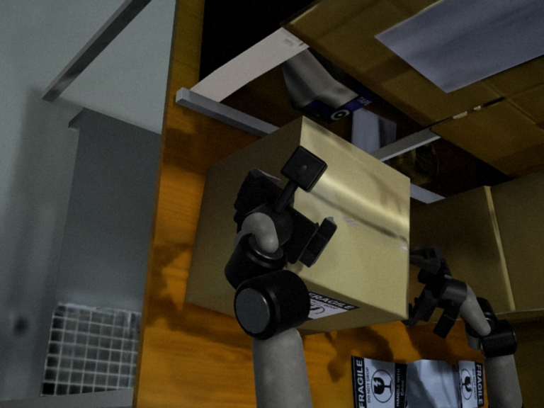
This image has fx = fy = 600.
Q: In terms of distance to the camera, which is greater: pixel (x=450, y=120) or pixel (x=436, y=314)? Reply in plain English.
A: Pixel (x=436, y=314) is the more distant one.
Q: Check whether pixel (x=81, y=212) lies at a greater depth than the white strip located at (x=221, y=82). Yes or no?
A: Yes.
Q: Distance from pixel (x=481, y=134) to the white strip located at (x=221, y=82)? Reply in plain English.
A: Around 49.9 cm.
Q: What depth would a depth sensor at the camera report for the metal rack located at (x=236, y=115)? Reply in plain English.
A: The metal rack located at (x=236, y=115) sits about 112.7 cm away.
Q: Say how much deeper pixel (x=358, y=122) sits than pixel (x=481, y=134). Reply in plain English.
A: It's 27.5 cm deeper.
